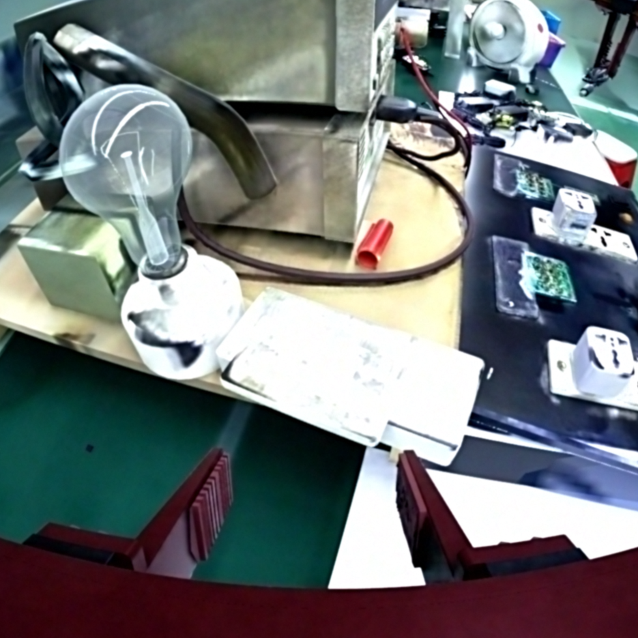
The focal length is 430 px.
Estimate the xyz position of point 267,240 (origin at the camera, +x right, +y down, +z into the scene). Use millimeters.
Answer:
(-44, -68, 367)

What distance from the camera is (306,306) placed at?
279mm

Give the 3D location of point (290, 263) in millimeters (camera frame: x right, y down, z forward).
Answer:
(-23, -44, 346)

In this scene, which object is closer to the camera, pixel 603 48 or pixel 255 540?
pixel 255 540

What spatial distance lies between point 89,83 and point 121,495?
0.319m

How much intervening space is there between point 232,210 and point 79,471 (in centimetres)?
25.3

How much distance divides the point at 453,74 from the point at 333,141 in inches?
37.51

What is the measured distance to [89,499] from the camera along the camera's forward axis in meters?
0.297

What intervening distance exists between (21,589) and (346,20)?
272 millimetres

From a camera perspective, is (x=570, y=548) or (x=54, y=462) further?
(x=54, y=462)

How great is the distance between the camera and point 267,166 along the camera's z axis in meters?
0.281

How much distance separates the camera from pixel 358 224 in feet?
1.110

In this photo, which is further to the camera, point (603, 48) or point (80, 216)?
point (603, 48)

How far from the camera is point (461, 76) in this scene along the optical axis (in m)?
0.965

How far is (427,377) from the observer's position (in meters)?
0.240

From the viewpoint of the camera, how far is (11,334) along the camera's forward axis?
411 millimetres

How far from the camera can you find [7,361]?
0.391 m

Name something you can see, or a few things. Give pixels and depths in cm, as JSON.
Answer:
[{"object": "white rectangular box", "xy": [410, 379], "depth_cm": 23.9}, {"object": "white drum-shaped fan", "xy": [493, 24], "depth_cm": 91.1}]
